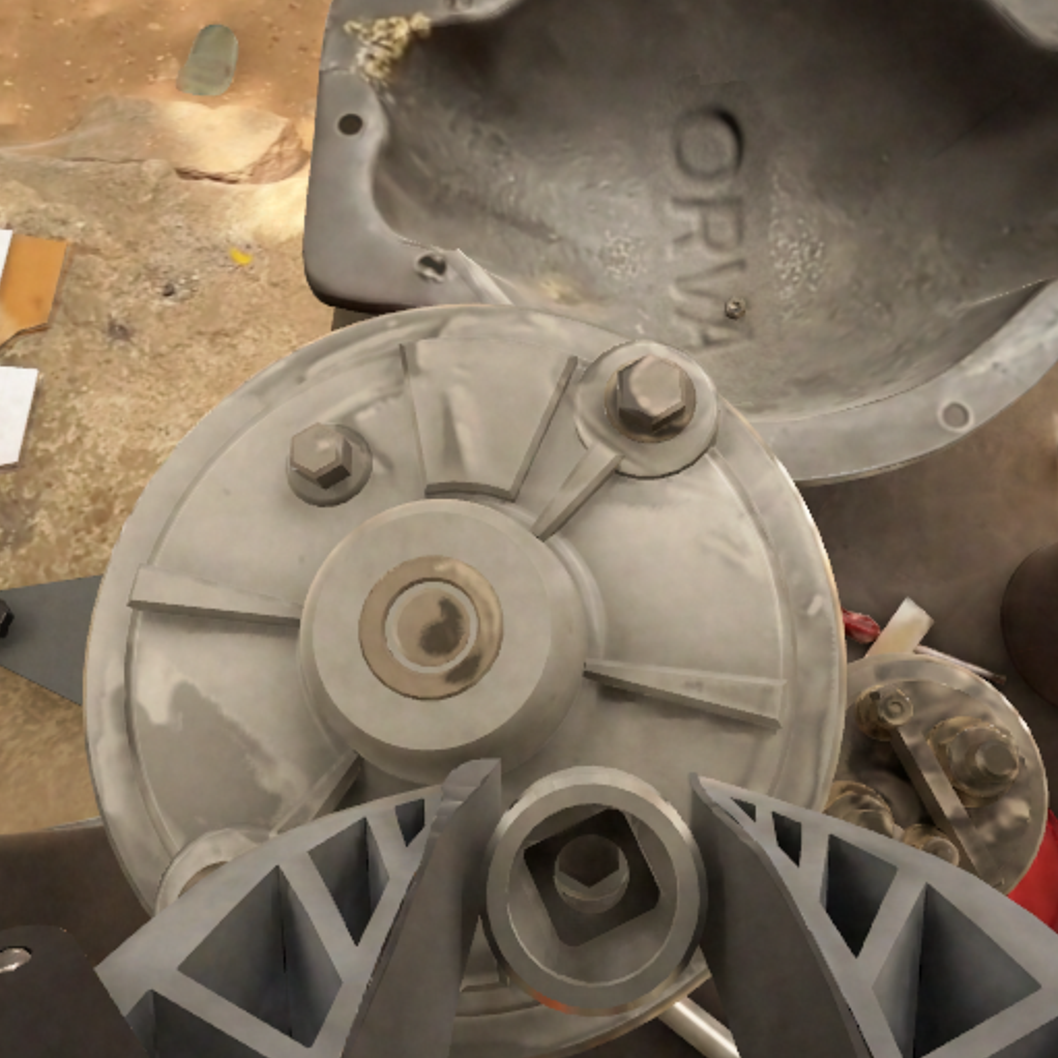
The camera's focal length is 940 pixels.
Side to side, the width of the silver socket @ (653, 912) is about 1 inch.
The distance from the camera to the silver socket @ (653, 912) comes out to 4 inches.
